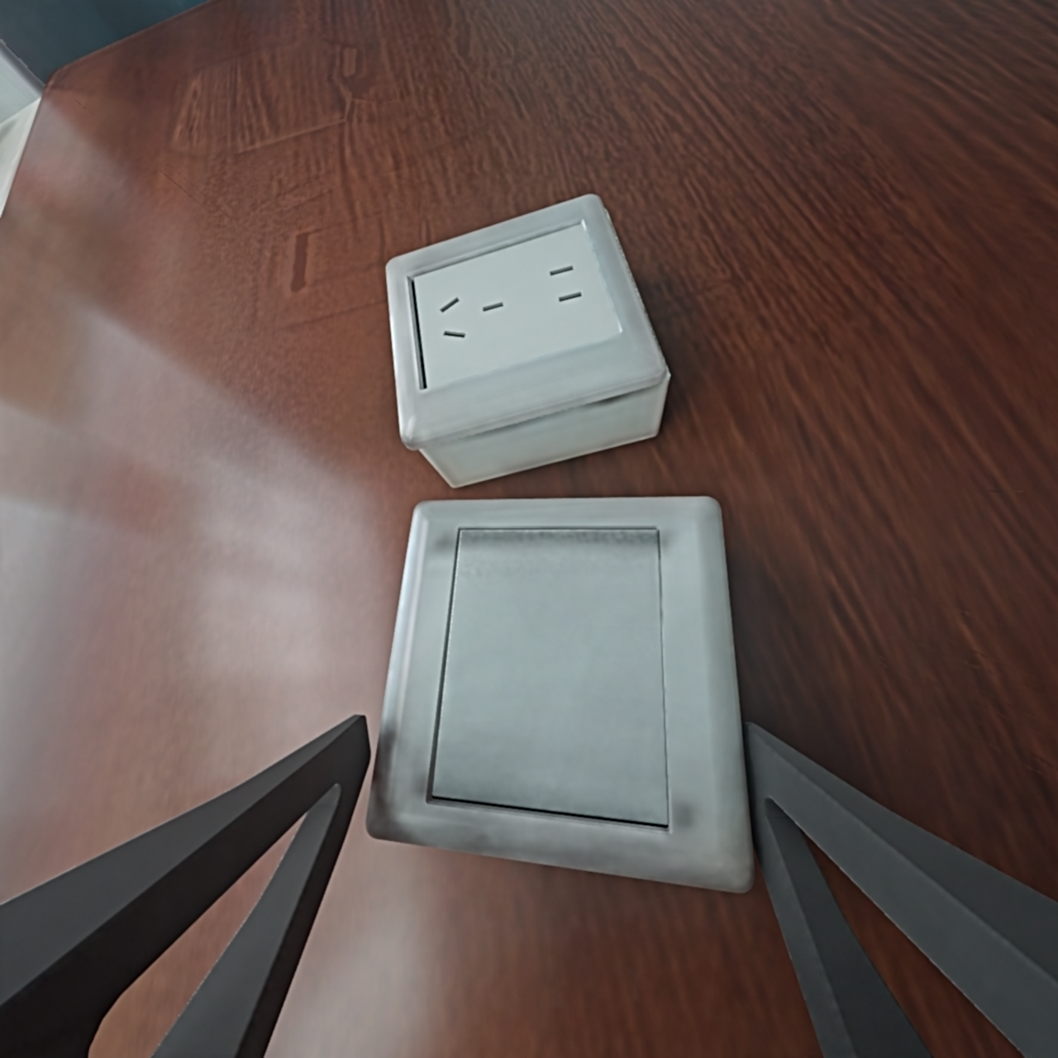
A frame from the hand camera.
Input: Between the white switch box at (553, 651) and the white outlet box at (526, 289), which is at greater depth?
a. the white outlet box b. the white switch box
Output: a.
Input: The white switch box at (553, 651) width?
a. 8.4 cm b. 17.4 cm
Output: a.
